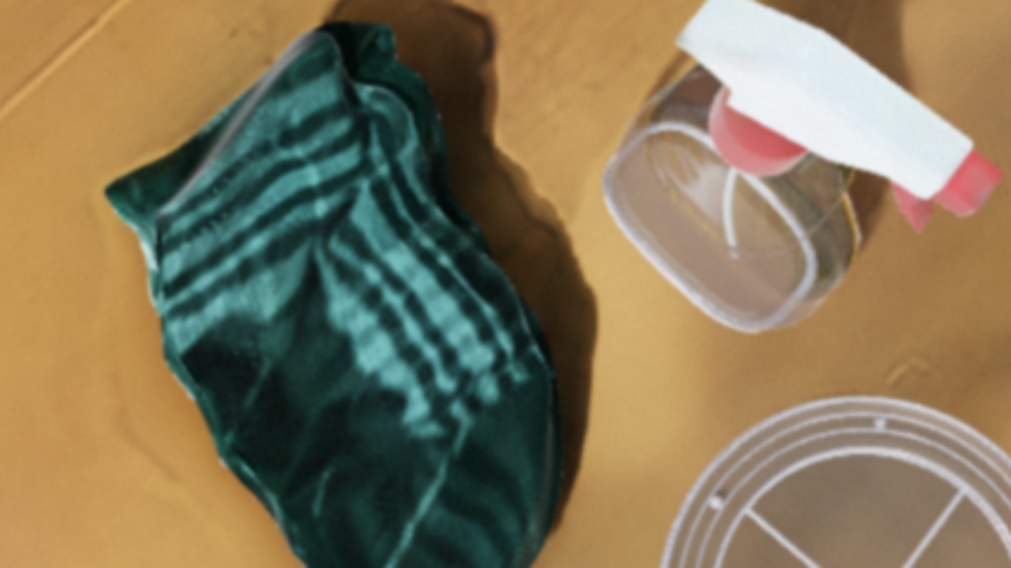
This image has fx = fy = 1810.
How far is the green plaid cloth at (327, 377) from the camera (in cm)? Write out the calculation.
Actual size: about 12.7 cm
Edge pixels: (212, 433), (515, 289)
Size in pixels = sqrt((515 - 212)^2 + (433 - 289)^2) = 335 px
Depth = focal length * actual size / size in pixels = 1810 * 12.7 / 335 = 68.6 cm
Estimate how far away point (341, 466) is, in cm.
66.2
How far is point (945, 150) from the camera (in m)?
0.508
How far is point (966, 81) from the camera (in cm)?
75.8
